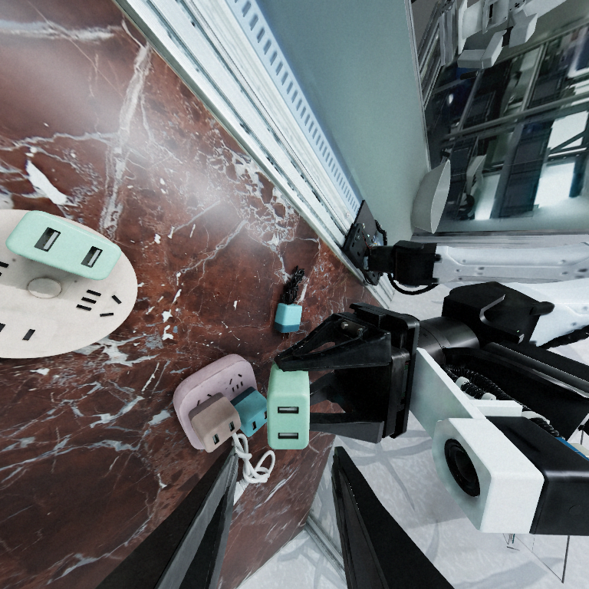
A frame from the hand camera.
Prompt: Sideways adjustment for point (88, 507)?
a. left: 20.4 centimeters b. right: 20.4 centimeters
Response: a.

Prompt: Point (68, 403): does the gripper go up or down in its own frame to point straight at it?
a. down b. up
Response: a.

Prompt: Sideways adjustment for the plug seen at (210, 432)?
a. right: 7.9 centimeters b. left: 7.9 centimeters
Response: b.

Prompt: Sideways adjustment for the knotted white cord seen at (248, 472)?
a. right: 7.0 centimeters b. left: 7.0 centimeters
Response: b.

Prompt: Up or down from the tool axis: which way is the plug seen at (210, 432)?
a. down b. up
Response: a.

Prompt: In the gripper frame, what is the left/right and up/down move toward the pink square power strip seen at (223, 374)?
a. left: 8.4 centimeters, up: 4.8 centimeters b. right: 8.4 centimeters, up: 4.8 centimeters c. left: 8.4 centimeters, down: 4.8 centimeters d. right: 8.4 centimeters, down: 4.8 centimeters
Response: c.

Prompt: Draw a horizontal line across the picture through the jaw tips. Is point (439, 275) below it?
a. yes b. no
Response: b.

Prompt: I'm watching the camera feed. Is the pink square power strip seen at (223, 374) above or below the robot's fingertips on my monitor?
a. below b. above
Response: b.

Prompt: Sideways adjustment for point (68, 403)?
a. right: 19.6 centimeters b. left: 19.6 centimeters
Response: b.

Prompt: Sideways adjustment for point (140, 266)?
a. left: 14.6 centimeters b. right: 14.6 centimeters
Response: a.

